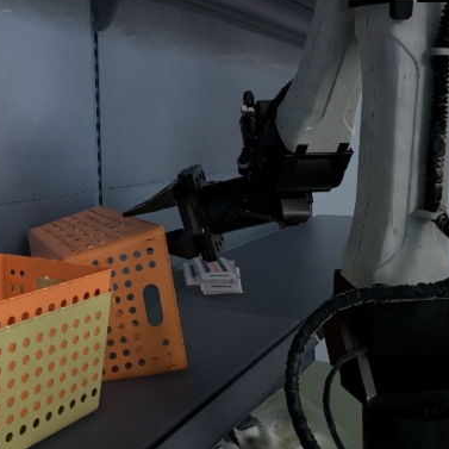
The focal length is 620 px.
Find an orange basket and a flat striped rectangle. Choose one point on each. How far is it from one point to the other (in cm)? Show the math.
Orange basket: at (170, 324), depth: about 68.7 cm
Flat striped rectangle: at (214, 272), depth: about 104.2 cm
Offset in the image plane: about 9.4 cm
Depth offset = 104.2 - 68.7 = 35.5 cm
Straight-line distance = sqrt(offset in the image plane^2 + depth offset^2) = sqrt(9.4^2 + 35.5^2) = 36.7 cm
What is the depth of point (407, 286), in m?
0.379
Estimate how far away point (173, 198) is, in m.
0.675
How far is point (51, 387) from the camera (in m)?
0.542
